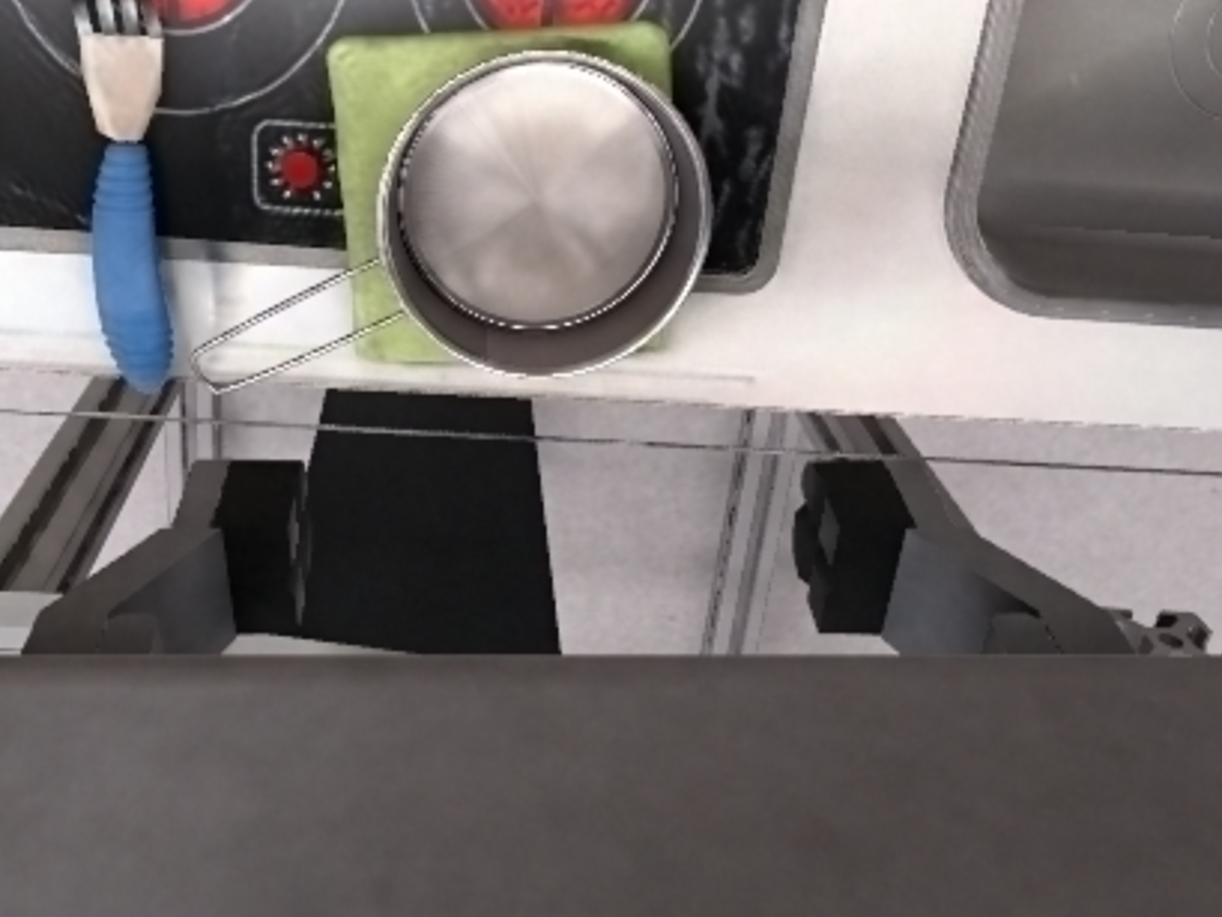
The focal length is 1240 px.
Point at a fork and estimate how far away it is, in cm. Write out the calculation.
Location: (126, 207)
Endpoints: (117, 33), (148, 393)
Span in pixels = √((148 − 117)² + (393 − 33)²) = 361 px
Real span ≈ 11.8 cm
Depth = focal length × real span / span in pixels = 1240 × 11.8 / 361 = 40.5 cm
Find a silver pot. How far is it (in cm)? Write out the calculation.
Location: (575, 264)
Endpoints: (379, 189), (580, 373)
Span in pixels = √((580 − 379)² + (373 − 189)²) = 273 px
Real span ≈ 8.5 cm
Depth = focal length × real span / span in pixels = 1240 × 8.5 / 273 = 38.6 cm
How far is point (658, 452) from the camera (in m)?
1.045
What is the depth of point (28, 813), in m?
0.104
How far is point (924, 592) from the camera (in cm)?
15.2
